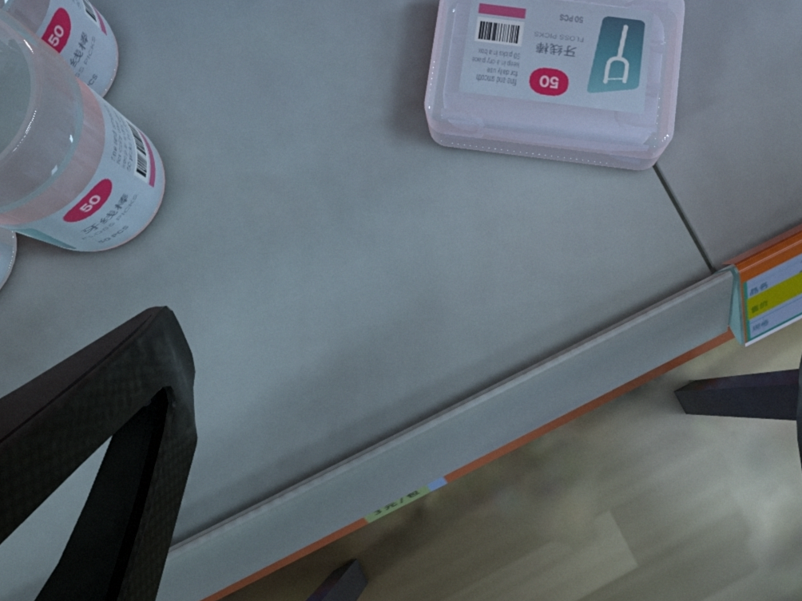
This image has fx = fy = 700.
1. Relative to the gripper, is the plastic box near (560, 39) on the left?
No.
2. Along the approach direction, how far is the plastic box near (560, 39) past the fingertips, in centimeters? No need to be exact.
15 cm.
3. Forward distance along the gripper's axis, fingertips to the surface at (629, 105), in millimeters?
133 mm.
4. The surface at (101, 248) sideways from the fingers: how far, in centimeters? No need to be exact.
Left: 13 cm.
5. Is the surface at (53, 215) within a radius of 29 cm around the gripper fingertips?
Yes.
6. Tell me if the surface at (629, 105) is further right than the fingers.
Yes.
